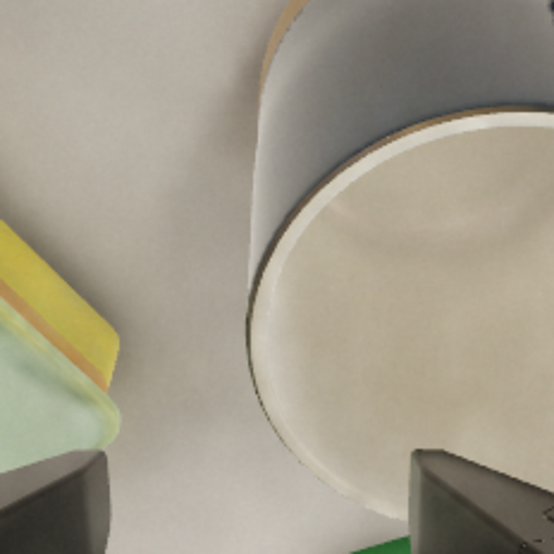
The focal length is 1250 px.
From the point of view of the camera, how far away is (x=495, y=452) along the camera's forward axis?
224mm

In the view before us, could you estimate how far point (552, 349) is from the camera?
24.2 centimetres

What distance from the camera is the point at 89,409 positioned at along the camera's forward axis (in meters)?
0.273

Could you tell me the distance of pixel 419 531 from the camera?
14.0 centimetres

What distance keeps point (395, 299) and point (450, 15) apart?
7.9cm

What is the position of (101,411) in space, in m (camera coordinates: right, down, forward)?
(-0.039, 0.030, 0.276)

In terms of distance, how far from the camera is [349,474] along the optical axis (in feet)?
0.680

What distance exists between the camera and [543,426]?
22.6cm

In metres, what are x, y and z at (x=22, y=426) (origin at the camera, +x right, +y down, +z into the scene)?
(-0.055, 0.033, 0.272)

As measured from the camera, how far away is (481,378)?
24.3cm

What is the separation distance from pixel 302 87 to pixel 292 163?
0.084 ft

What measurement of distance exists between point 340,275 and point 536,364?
4.7 centimetres

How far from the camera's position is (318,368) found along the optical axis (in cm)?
22.6

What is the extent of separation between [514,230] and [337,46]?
0.285 ft

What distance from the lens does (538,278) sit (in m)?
0.264

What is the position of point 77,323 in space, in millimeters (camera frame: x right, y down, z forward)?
(-48, 11, 299)
